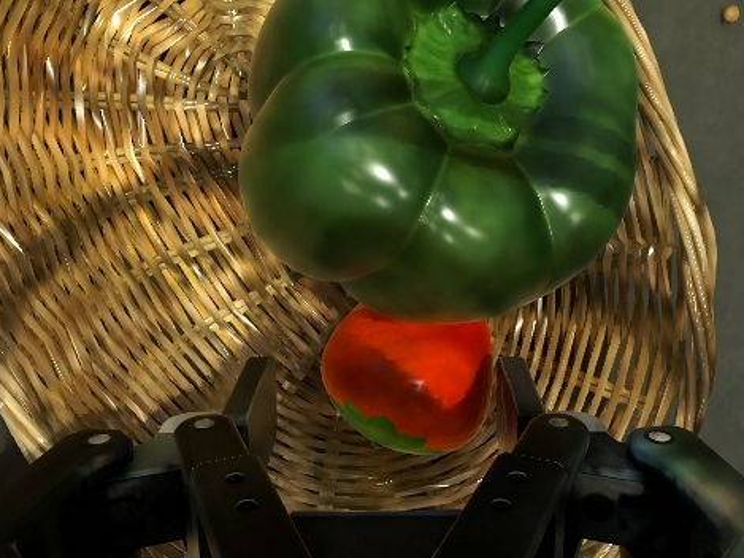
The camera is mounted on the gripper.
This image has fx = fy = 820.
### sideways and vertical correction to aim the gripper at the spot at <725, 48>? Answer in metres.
Right 0.103 m / up 0.084 m

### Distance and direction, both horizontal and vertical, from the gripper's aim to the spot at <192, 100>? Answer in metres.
Left 0.050 m / up 0.071 m

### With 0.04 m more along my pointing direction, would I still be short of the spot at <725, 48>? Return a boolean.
True

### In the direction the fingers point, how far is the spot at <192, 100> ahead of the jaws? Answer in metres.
0.019 m

